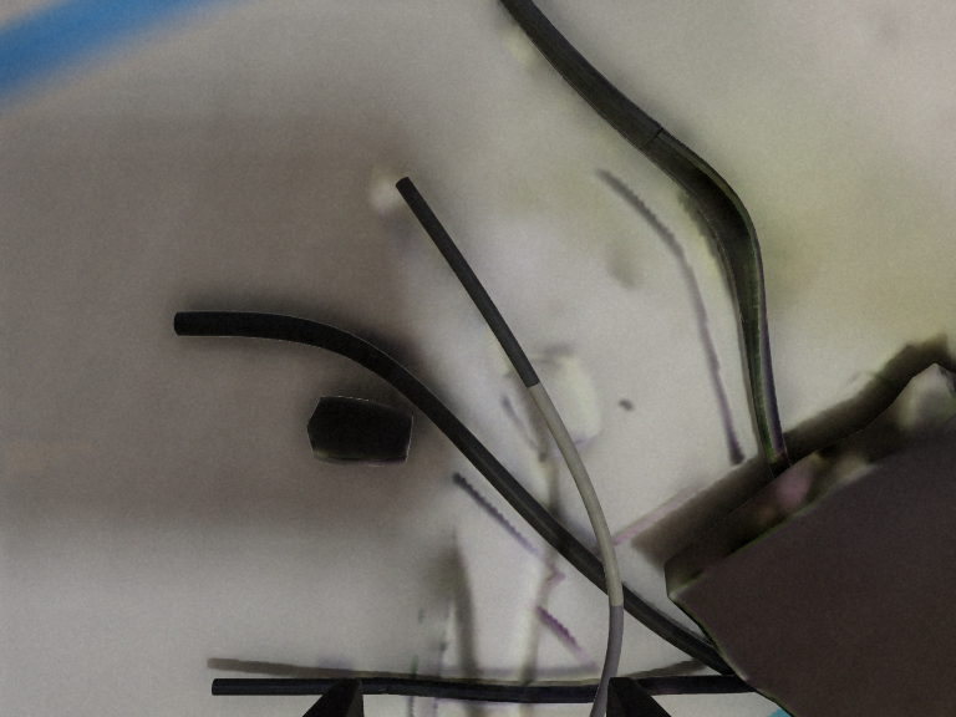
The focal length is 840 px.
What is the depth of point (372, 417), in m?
0.153
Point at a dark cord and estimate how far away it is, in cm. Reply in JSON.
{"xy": [708, 189], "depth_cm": 13.0}
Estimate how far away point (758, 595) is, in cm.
15.3
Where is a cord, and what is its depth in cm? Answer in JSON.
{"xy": [449, 249], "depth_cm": 13.6}
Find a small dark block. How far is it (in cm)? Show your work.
Pixel: (361, 438)
Opposite edges: (306, 426), (410, 439)
Size in pixels = sqrt((410 - 306)**2 + (439 - 426)**2) = 105 px
True size ~ 1.9 cm
Distance from the camera = focal length * true size / size in pixels = 840 * 1.9 / 105 = 15.2 cm
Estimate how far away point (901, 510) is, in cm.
14.6
